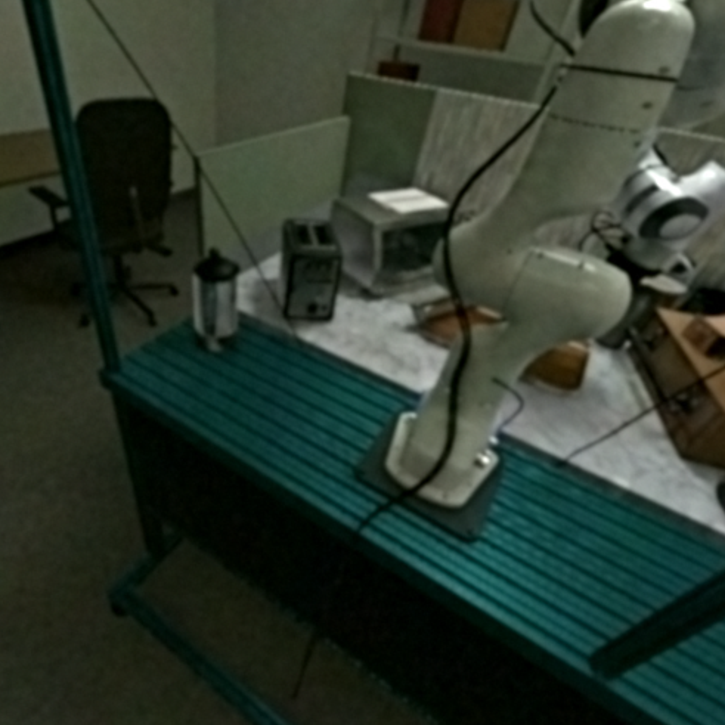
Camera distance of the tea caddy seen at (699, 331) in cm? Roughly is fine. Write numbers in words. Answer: one hundred ten centimetres
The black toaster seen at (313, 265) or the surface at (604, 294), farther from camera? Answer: the black toaster seen at (313, 265)
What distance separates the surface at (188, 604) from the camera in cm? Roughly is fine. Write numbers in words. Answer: one hundred twenty-eight centimetres
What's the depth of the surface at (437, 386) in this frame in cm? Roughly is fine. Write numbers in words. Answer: seventy-nine centimetres
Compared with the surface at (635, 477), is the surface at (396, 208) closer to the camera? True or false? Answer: false
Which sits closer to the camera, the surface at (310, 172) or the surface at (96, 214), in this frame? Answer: the surface at (310, 172)
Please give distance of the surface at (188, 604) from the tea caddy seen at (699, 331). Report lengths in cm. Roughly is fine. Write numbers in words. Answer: one hundred fifty-two centimetres
